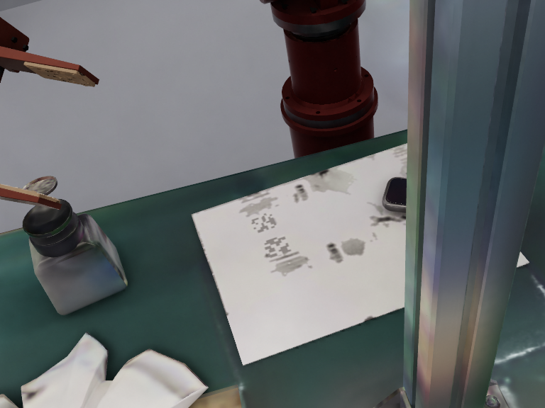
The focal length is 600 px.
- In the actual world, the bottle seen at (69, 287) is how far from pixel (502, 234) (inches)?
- 16.1 in
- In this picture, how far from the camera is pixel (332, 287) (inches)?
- 21.5 in
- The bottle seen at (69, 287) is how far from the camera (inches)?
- 21.6 in
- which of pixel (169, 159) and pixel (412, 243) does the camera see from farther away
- pixel (169, 159)
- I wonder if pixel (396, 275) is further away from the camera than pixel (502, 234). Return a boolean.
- true
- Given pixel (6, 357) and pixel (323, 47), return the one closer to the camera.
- pixel (6, 357)
